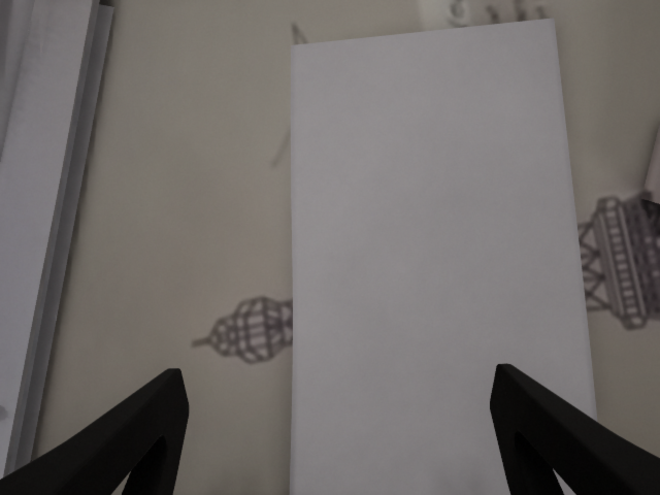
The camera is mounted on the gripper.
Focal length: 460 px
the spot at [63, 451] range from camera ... 7.1 cm
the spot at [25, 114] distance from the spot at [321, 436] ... 15.2 cm
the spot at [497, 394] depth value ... 10.5 cm
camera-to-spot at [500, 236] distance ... 17.1 cm
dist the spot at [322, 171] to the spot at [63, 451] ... 12.7 cm
